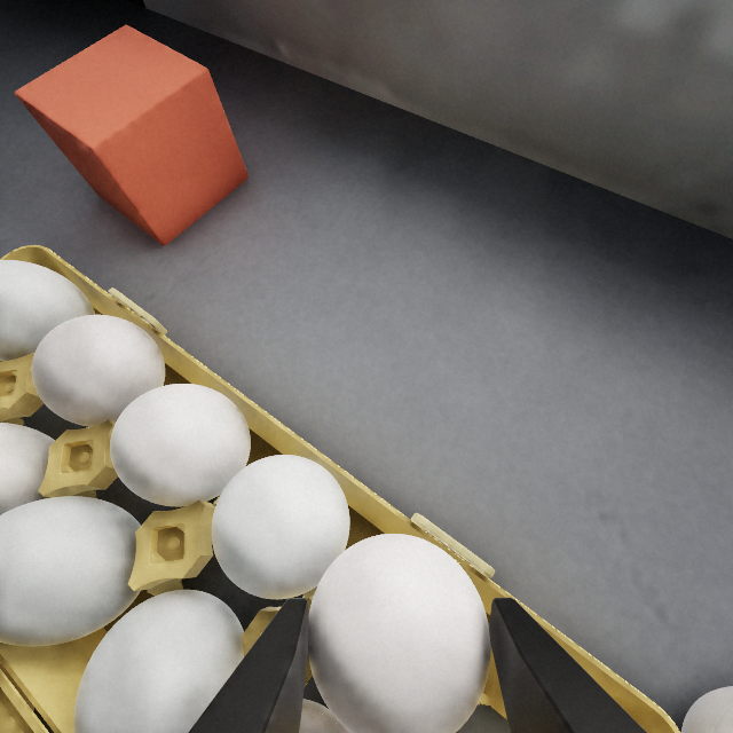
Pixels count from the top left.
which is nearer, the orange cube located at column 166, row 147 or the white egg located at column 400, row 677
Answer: The white egg is nearer the lens.
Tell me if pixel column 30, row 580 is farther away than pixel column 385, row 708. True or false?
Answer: true
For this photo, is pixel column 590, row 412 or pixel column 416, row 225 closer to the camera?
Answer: Pixel column 590, row 412, I think.
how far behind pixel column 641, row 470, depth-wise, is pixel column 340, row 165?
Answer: 74 millimeters.
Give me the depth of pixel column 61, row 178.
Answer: Approximately 236 millimeters.
